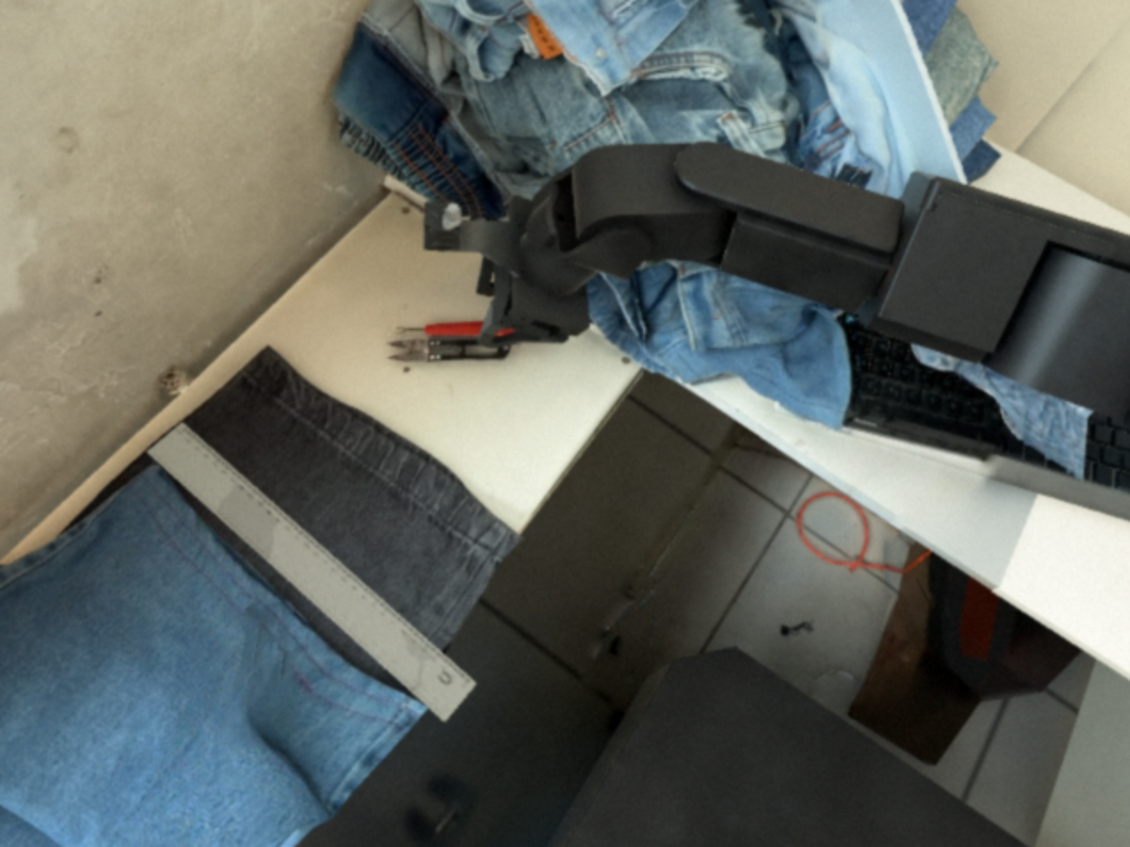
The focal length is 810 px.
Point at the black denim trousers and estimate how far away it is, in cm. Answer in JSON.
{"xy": [425, 517], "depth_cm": 64.2}
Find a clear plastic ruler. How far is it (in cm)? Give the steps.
Location: (262, 519)
Edge pixels: (163, 438), (461, 702)
Apparent span = √((461 - 163)² + (702 - 438)²) = 398 px
True span ≈ 31.0 cm
Distance = focal length × true span / apparent span = 810 × 31.0 / 398 = 63.1 cm
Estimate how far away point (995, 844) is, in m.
1.044
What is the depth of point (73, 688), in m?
0.539
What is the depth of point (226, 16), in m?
0.518
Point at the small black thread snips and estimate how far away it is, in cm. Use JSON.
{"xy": [421, 352], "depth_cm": 70.3}
